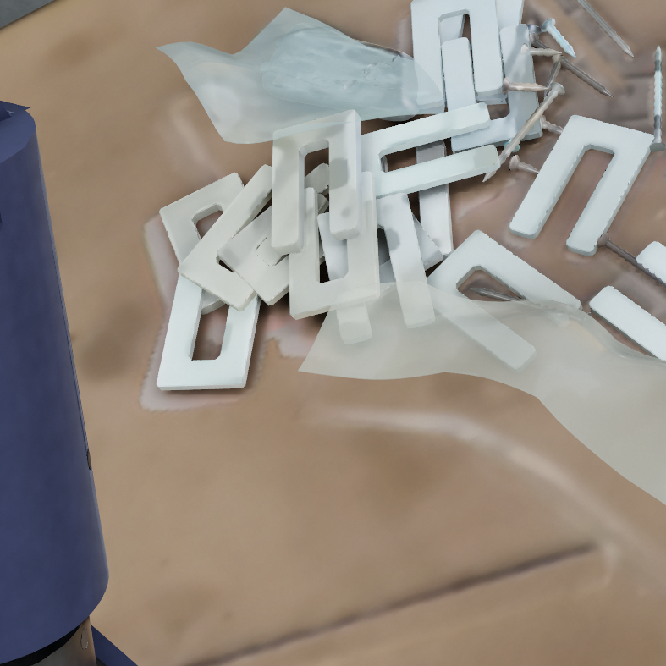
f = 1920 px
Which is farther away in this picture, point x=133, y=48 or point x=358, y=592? point x=133, y=48
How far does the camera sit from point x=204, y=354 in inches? 26.4 inches
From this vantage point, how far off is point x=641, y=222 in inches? 25.3 inches
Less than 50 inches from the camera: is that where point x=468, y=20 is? yes
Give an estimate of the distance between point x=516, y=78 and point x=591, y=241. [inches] 3.0 inches
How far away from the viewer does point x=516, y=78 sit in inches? 26.9 inches
